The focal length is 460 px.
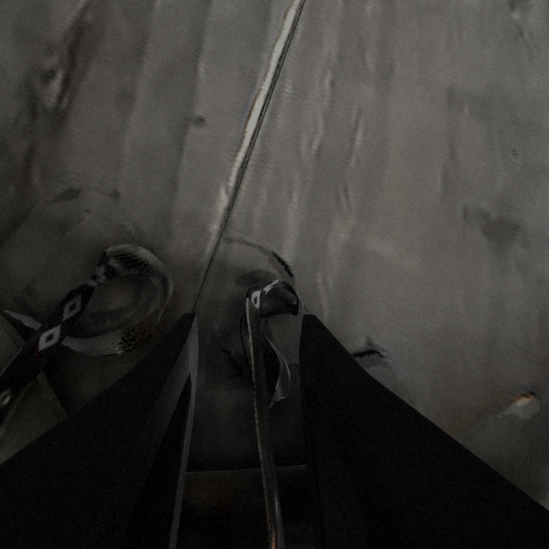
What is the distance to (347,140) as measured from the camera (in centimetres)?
15.1

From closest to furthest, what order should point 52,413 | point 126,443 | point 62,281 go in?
1. point 126,443
2. point 52,413
3. point 62,281

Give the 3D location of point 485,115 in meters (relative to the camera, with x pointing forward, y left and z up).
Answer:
(0.156, -0.072, 0.054)

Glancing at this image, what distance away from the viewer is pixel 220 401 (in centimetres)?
13.3

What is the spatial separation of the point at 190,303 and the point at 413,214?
0.250ft

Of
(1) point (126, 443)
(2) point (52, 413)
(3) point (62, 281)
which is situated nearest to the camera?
(1) point (126, 443)

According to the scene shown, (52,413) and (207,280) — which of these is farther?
(207,280)

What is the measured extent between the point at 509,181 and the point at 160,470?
137 millimetres

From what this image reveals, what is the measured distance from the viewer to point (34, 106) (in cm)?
14.6

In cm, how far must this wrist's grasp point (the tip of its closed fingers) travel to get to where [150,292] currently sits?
3.8

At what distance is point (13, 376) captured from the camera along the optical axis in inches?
4.35

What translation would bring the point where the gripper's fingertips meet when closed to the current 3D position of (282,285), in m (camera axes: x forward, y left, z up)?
(0.016, -0.009, 0.012)

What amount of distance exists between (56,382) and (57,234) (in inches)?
1.72

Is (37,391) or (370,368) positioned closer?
(37,391)

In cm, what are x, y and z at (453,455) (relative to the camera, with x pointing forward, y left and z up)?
(6.0, -2.3, -2.3)

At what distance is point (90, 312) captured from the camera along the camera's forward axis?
0.136m

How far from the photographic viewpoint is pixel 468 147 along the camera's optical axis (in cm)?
15.3

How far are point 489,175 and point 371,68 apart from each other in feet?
0.176

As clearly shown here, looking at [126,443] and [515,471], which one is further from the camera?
[515,471]

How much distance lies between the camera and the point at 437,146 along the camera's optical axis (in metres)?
0.153

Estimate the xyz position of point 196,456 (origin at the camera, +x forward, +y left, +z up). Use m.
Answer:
(0.130, 0.022, -0.052)

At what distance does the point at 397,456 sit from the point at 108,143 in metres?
0.128

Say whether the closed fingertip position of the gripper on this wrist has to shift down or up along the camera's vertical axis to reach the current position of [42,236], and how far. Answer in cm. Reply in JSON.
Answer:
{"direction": "up", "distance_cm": 2.6}

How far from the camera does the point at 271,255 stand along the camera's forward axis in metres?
0.142

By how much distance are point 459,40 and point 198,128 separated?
0.096 meters

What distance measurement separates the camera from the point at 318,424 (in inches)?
4.01

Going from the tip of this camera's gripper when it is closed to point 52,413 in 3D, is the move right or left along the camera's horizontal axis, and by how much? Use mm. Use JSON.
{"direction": "left", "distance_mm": 50}
